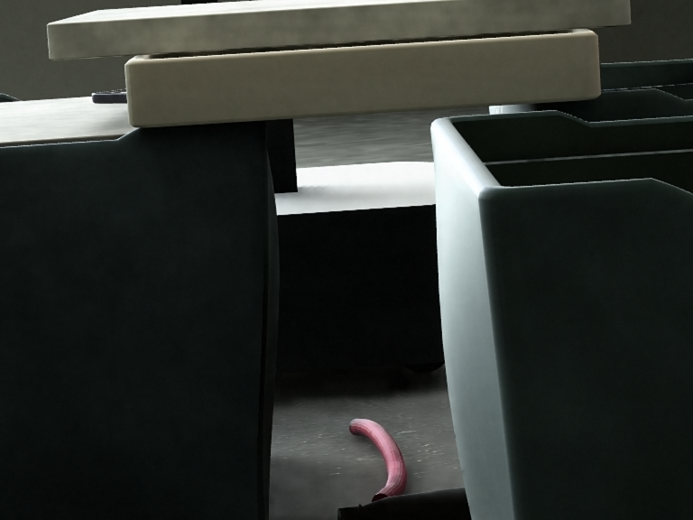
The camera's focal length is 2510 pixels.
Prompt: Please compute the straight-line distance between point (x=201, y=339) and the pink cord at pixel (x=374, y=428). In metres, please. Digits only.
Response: 0.60

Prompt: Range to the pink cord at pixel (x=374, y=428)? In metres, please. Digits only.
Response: 2.96

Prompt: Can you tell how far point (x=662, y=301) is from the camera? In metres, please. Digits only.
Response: 1.65

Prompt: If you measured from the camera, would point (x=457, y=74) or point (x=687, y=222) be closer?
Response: point (x=687, y=222)

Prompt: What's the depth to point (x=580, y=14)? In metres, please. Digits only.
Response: 2.39

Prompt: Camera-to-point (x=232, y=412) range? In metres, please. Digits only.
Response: 2.43

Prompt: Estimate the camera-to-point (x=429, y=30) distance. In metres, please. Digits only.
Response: 2.40

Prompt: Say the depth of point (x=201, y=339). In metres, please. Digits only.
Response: 2.40

